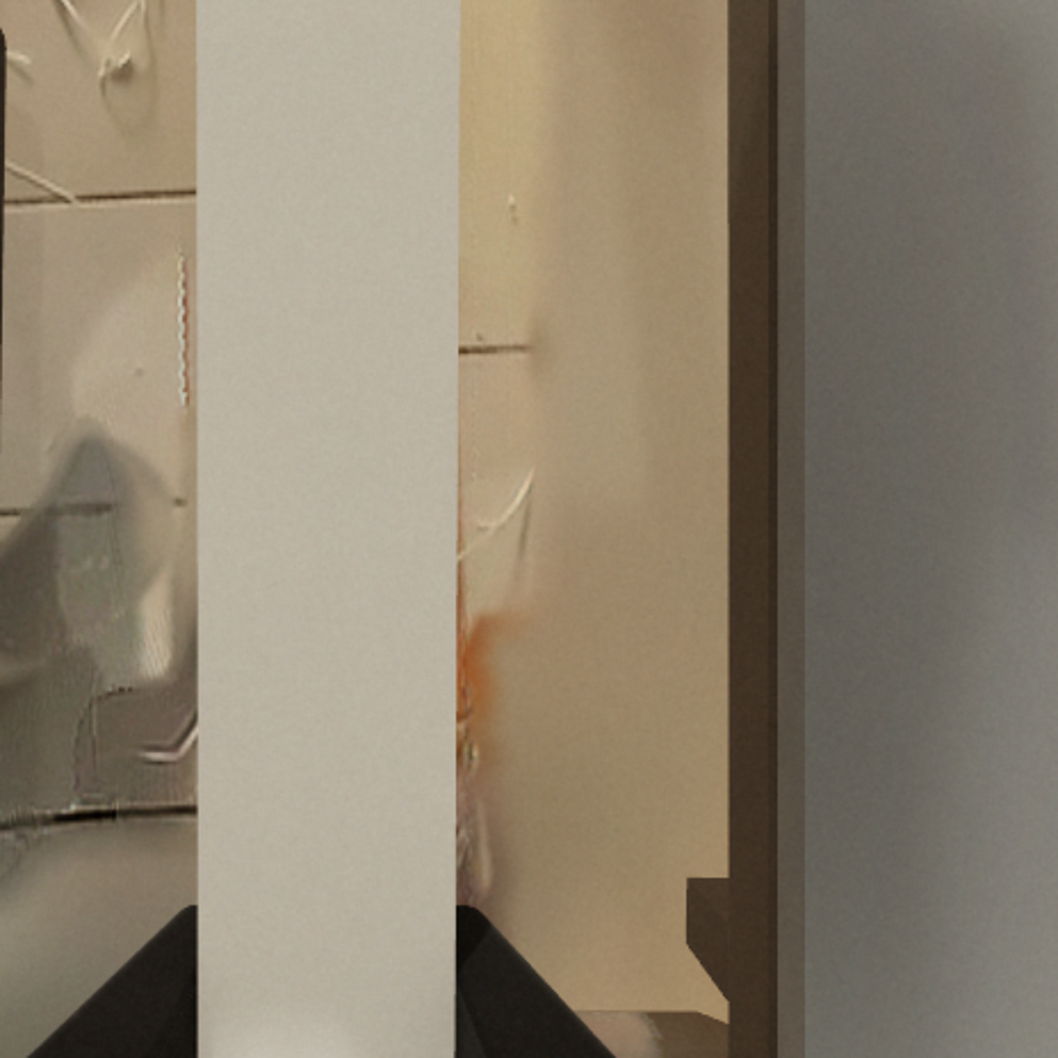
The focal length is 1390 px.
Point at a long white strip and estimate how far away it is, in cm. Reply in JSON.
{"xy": [343, 210], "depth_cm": 8.7}
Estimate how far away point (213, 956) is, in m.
0.089
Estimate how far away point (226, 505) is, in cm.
8.8
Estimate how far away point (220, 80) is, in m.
0.087
